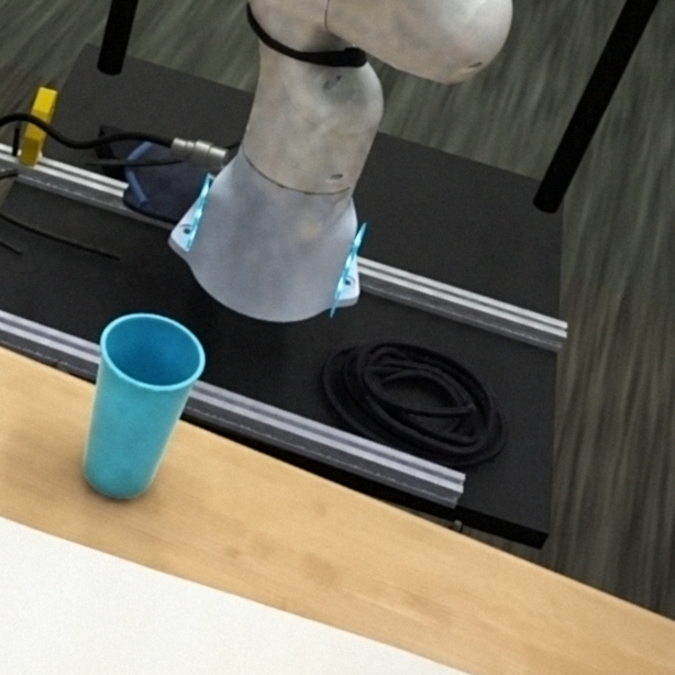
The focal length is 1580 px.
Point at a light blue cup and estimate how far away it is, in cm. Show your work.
Pixel: (130, 454)
Edge pixels: (131, 496), (157, 315)
Size in the image = √((157 - 131)² + (496 - 315)²) = 183 px
True size ≈ 14.2 cm
Depth = focal length · true size / size in the image = 1580 · 14.2 / 183 = 122.6 cm
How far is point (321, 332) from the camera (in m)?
1.643
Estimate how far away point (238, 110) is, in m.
1.921
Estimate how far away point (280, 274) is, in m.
1.430
